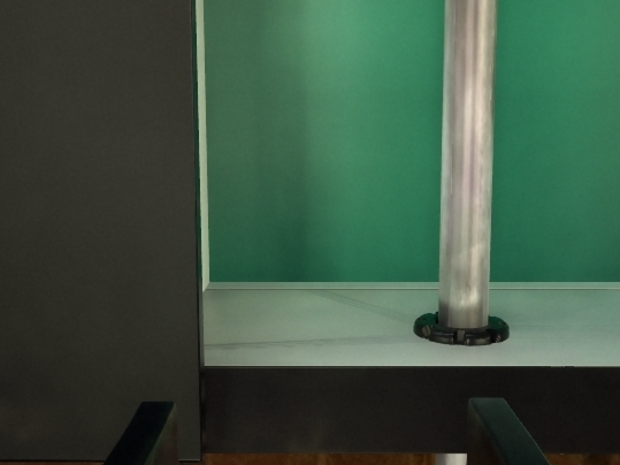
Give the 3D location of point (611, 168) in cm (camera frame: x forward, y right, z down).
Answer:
(30.5, 12.5, -2.6)

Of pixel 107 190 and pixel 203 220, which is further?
pixel 203 220

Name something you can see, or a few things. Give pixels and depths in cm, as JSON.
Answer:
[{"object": "foosball rod", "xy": [469, 116], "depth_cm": 22.2}]

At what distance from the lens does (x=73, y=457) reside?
0.20m

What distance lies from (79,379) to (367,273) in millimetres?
143

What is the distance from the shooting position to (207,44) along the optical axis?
0.988 feet

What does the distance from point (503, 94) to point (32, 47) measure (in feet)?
0.62

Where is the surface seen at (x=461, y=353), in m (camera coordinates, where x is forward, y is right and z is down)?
(0.217, 0.045, 0.036)

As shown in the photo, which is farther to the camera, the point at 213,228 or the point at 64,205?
the point at 213,228

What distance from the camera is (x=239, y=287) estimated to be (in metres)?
0.30

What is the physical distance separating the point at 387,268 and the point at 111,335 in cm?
14.3

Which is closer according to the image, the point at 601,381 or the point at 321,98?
the point at 601,381

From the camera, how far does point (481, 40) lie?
218 mm

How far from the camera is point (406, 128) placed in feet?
1.00

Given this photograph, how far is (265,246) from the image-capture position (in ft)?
1.03

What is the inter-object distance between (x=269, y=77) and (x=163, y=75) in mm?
117

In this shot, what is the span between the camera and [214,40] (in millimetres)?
301

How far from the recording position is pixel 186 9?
0.614ft
